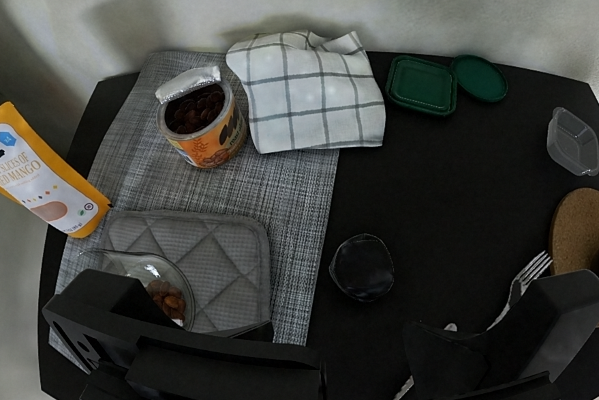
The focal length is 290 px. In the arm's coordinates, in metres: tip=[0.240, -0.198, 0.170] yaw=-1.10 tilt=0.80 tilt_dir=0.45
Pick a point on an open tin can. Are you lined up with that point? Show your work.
Open tin can: at (195, 149)
Spot straight below the gripper: (336, 318)
Offset right in the picture ≈ -0.138 m
Offset up in the picture ≈ 0.148 m
Picture right, in the arm's axes = (cos(yaw), sin(yaw)) = (cos(-1.10), sin(-1.10)) = (0.454, -0.891)
Picture up, in the arm's axes = (-sin(yaw), cos(yaw)) = (0.891, 0.454)
Move = offset right × picture right + offset up × picture up = -0.138 × (0.454, -0.891) + 0.148 × (0.891, 0.454) = (0.069, 0.190) m
Goal = tip + move = (0.240, -0.198) + (0.069, 0.190) = (0.309, -0.008) m
Distance to move = √(0.069² + 0.190²) = 0.202 m
Lined up (within 0.02 m)? 0.202 ≥ 0.02, so no
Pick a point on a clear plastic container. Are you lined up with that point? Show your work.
Clear plastic container: at (575, 155)
Spot straight below the gripper: (336, 318)
Offset right in the picture ≈ 0.339 m
Offset up in the picture ≈ 0.177 m
Picture right, in the arm's axes = (cos(yaw), sin(yaw)) = (cos(-1.10), sin(-1.10)) = (0.454, -0.891)
Picture up, in the arm's axes = (-sin(yaw), cos(yaw)) = (0.891, 0.454)
Move = offset right × picture right + offset up × picture up = 0.339 × (0.454, -0.891) + 0.177 × (0.891, 0.454) = (0.312, -0.222) m
Goal = tip + move = (0.240, -0.198) + (0.312, -0.222) = (0.552, -0.420) m
Distance to move = √(0.312² + (-0.222)²) = 0.383 m
Lined up (within 0.02 m)? 0.383 ≥ 0.02, so no
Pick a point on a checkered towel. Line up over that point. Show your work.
Checkered towel: at (316, 87)
Spot straight below the gripper: (336, 318)
Offset right in the picture ≈ -0.021 m
Offset up in the picture ≈ 0.218 m
Picture right, in the arm's axes = (cos(yaw), sin(yaw)) = (cos(-1.10), sin(-1.10)) = (0.454, -0.891)
Picture up, in the arm's axes = (-sin(yaw), cos(yaw)) = (0.891, 0.454)
Move = offset right × picture right + offset up × picture up = -0.021 × (0.454, -0.891) + 0.218 × (0.891, 0.454) = (0.185, 0.118) m
Goal = tip + move = (0.240, -0.198) + (0.185, 0.118) = (0.425, -0.080) m
Distance to move = √(0.185² + 0.118²) = 0.219 m
Lined up to begin with (within 0.02 m)? 0.219 ≥ 0.02, so no
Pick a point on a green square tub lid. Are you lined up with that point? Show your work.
Green square tub lid: at (413, 74)
Spot straight below the gripper: (336, 318)
Offset right in the picture ≈ 0.100 m
Offset up in the picture ≈ 0.288 m
Picture right, in the arm's axes = (cos(yaw), sin(yaw)) = (cos(-1.10), sin(-1.10)) = (0.454, -0.891)
Picture up, in the arm's axes = (-sin(yaw), cos(yaw)) = (0.891, 0.454)
Move = offset right × picture right + offset up × picture up = 0.100 × (0.454, -0.891) + 0.288 × (0.891, 0.454) = (0.302, 0.042) m
Goal = tip + move = (0.240, -0.198) + (0.302, 0.042) = (0.542, -0.156) m
Distance to move = √(0.302² + 0.042²) = 0.305 m
Lined up (within 0.02 m)? 0.305 ≥ 0.02, so no
